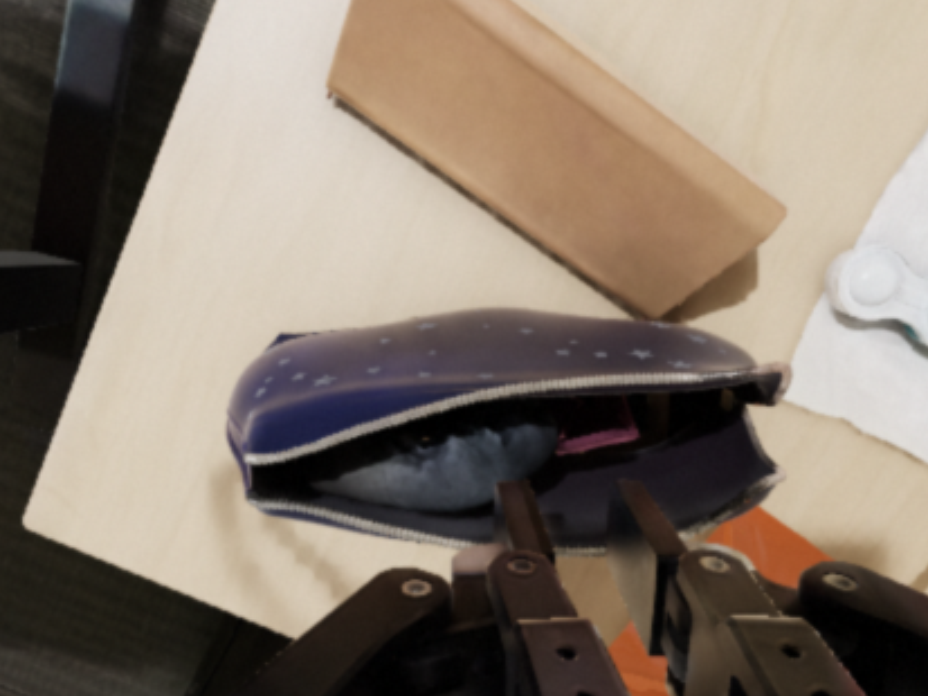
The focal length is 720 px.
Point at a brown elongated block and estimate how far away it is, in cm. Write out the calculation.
Position in the image: (461, 88)
Edge pixels: (483, 200), (595, 50)
Apparent size = √((595 - 483)² + (200 - 50)²) = 187 px
Actual size ≈ 6.5 cm
Distance from the camera = focal length × actual size / apparent size = 720 × 6.5 / 187 = 25.0 cm
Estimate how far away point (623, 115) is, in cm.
23.3
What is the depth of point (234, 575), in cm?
32.9
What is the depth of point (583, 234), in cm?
27.5
